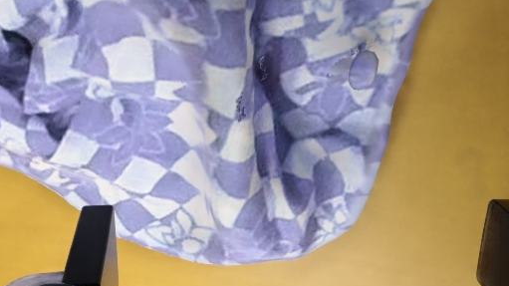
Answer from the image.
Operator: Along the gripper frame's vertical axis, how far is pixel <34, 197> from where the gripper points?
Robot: down by 0.054 m
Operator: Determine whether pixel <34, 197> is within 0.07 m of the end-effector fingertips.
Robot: nope
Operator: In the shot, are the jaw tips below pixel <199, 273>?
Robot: nope
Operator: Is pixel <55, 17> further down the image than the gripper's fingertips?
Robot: nope
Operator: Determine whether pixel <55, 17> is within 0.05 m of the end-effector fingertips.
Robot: nope
